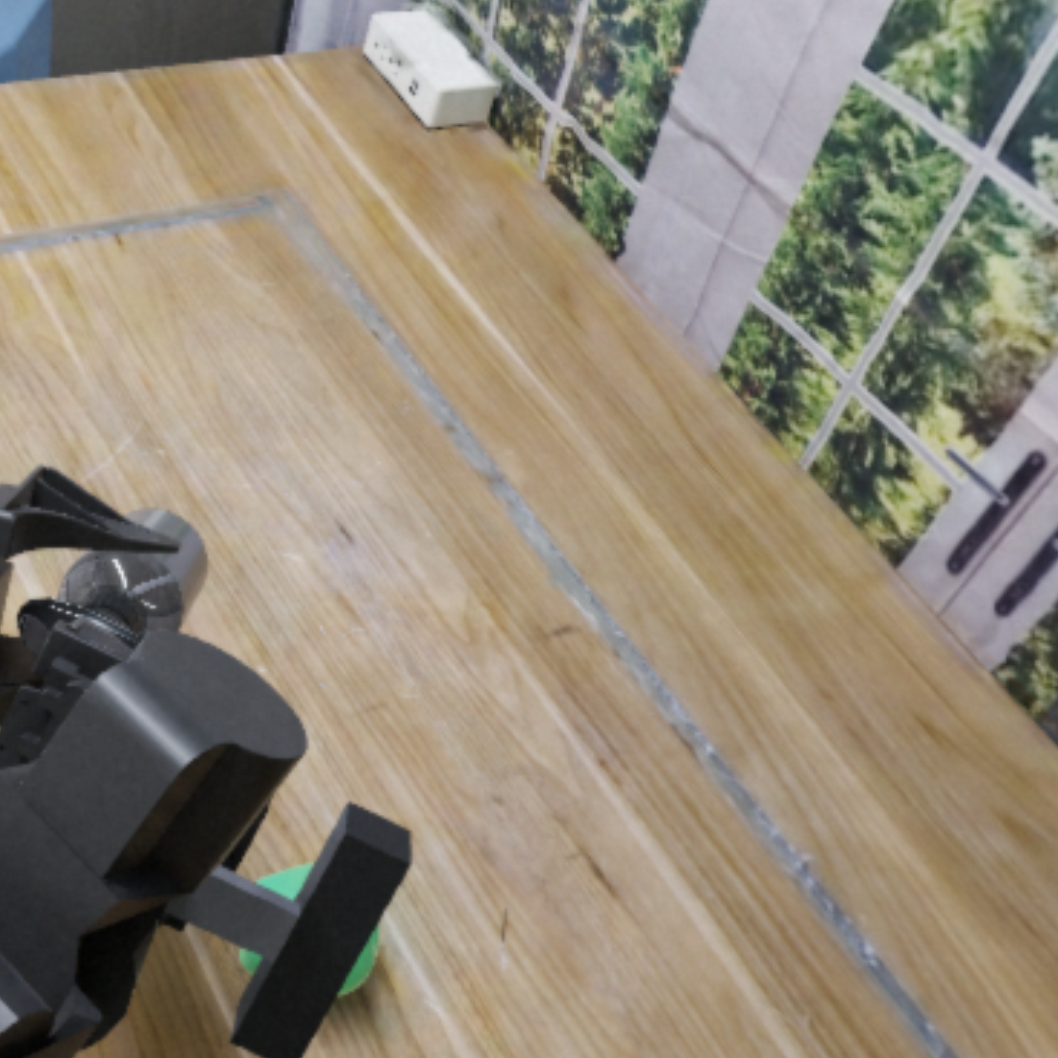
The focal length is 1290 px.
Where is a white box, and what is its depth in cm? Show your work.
Pixel: (439, 64)
Edges: (382, 14), (475, 123)
Size in the image = sqrt((475 - 382)**2 + (123 - 14)**2) = 143 px
Actual size ~ 14.9 cm
Depth = focal length * actual size / size in the image = 1290 * 14.9 / 143 = 134.4 cm
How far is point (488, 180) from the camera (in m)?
1.247
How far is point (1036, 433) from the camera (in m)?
0.886
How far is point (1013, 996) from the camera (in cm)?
79.5
